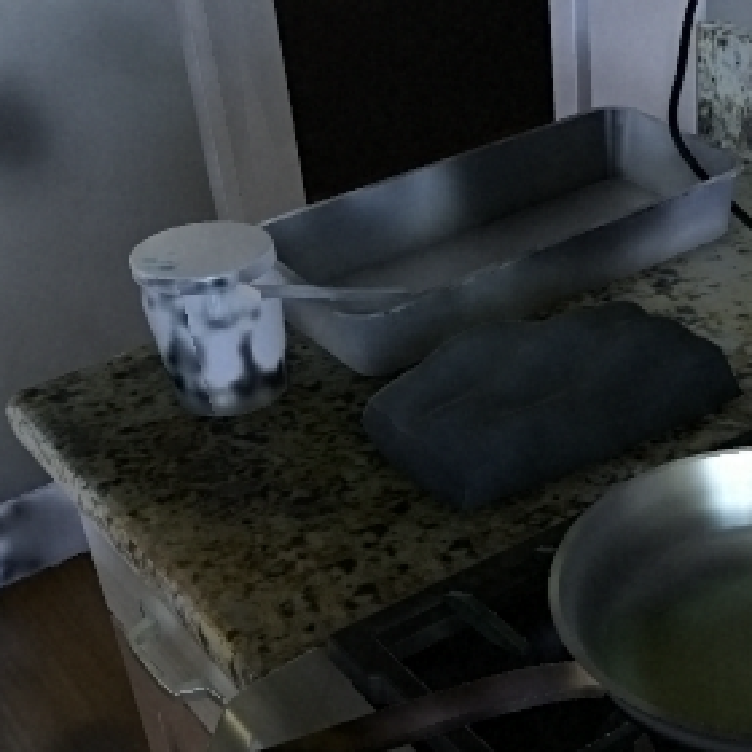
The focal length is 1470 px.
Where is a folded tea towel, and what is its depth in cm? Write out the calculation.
Pixel: (498, 412)
Edge pixels: (384, 454), (692, 331)
Span in pixels = √((692 − 384)² + (454 − 331)²) = 332 px
Physical span ≈ 21.5 cm
Distance = focal length × physical span / span in pixels = 1470 × 21.5 / 332 = 95.2 cm
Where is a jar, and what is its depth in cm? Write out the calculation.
Pixel: (213, 358)
Edge pixels: (194, 223), (241, 413)
Span in pixels = √((241 − 194)² + (413 − 223)²) = 196 px
Physical span ≈ 12.9 cm
Distance = focal length × physical span / span in pixels = 1470 × 12.9 / 196 = 96.8 cm
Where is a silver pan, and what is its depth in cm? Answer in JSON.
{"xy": [686, 557], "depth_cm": 74.5}
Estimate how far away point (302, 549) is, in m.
0.855
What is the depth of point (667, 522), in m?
0.740
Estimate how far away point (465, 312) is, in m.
1.019
